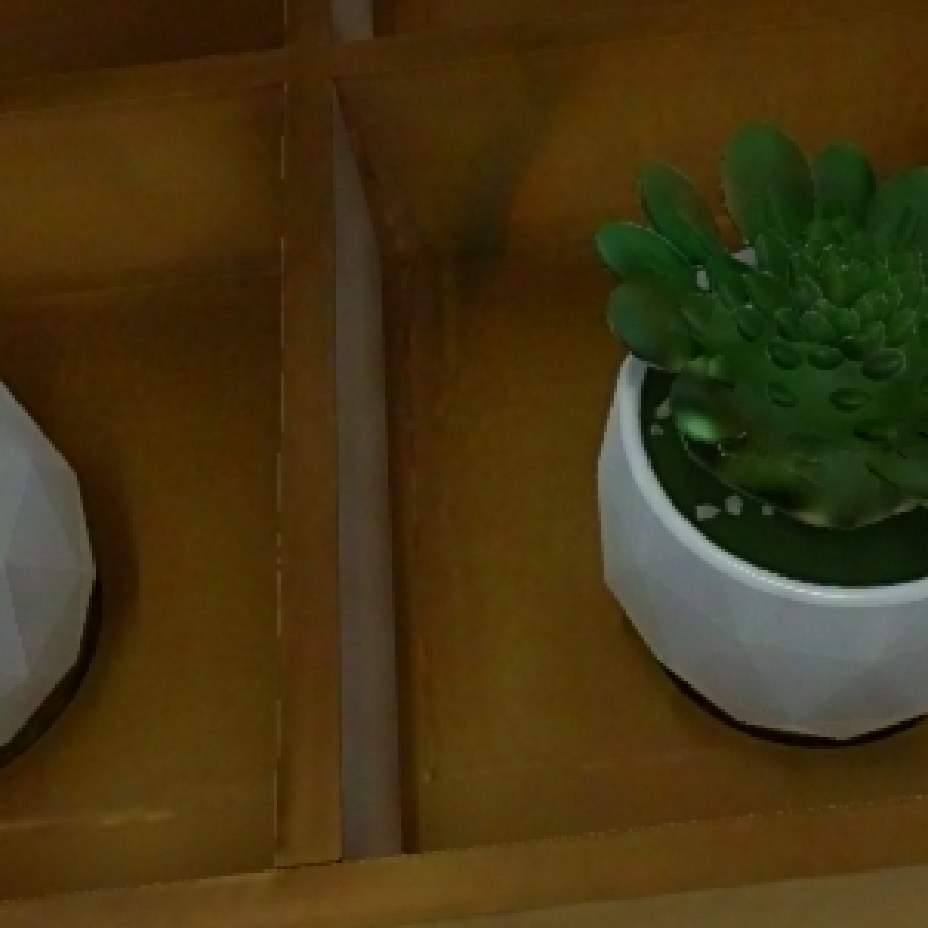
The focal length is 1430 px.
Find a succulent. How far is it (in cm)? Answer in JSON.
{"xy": [772, 568], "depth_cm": 16.1}
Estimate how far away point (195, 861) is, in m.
0.19
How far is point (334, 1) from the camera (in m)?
0.22
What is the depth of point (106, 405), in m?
0.23
